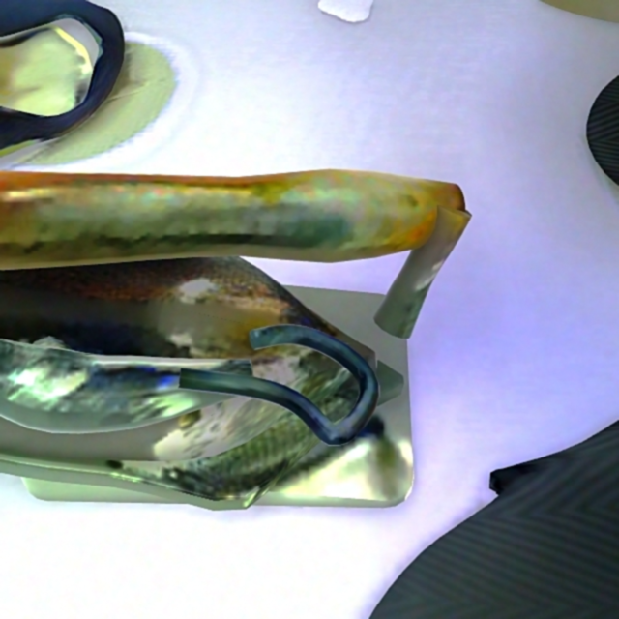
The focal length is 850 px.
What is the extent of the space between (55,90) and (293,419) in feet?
1.017

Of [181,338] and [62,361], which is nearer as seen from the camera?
[62,361]

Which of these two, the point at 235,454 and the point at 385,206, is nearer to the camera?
the point at 385,206

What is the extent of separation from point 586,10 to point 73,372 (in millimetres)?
461

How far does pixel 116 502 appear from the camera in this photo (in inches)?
13.48

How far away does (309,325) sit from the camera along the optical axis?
34.4 cm

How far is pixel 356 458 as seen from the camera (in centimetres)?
34.5

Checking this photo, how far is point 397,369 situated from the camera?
377mm

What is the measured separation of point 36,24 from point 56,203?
14.04 inches

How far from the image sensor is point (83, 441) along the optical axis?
0.308 metres

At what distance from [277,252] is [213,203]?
0.029 m

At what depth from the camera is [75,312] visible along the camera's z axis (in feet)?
1.042

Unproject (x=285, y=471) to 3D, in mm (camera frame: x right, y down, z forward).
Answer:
(-9, 63, 333)

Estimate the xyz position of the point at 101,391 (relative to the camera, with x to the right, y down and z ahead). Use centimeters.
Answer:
(-6.9, 2.7, 28.2)

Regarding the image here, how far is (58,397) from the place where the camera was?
28.0 cm

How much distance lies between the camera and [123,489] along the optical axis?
0.335 metres

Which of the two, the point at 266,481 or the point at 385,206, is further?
the point at 266,481

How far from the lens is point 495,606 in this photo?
0.305m

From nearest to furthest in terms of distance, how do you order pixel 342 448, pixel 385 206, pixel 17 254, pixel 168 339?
pixel 17 254 → pixel 385 206 → pixel 168 339 → pixel 342 448

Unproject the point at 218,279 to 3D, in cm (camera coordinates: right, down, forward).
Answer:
(-3.7, -1.2, 34.8)

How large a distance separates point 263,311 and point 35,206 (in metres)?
0.104

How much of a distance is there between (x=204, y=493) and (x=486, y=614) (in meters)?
0.111

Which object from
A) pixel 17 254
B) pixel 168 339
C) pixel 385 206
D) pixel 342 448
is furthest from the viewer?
pixel 342 448
